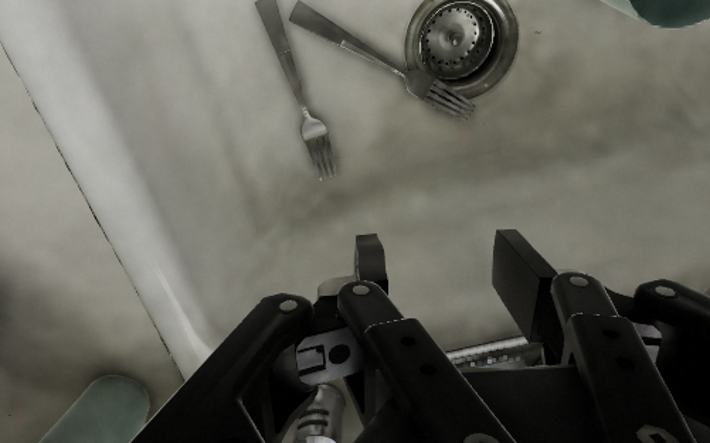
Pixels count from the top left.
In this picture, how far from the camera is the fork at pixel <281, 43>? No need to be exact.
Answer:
Roughly 0.47m from the viewpoint.
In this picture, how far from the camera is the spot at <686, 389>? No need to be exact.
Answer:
Roughly 0.12m from the viewpoint.
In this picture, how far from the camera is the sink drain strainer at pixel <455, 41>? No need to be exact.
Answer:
Roughly 0.50m from the viewpoint.
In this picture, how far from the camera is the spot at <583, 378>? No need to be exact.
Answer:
Roughly 0.09m from the viewpoint.
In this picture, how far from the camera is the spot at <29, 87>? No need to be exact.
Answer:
Roughly 0.31m from the viewpoint.
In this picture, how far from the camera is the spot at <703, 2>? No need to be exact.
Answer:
Roughly 0.37m from the viewpoint.
